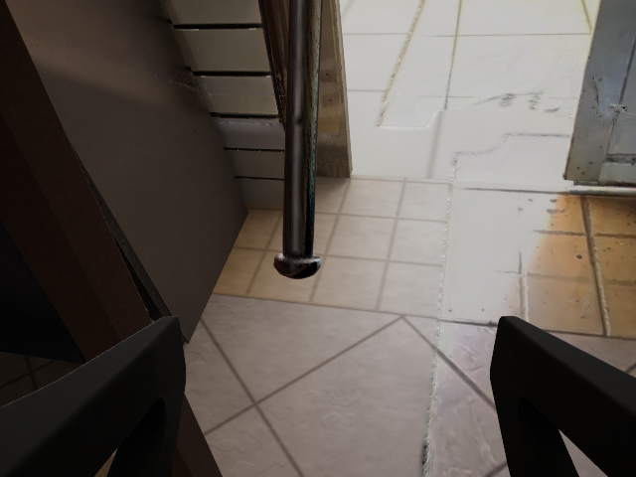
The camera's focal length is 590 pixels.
how far ahead along the gripper direction is pixel [27, 104]
[a] 14 centimeters
[b] 8 centimeters
[c] 26 centimeters
[d] 48 centimeters

c

How far ahead of your fingertips is pixel [70, 163], counting only the way the gripper faces?
[a] 61 centimeters
[b] 29 centimeters

b

Identify whether pixel [70, 163] is left or right of the gripper in the image.
[a] right
[b] left

b

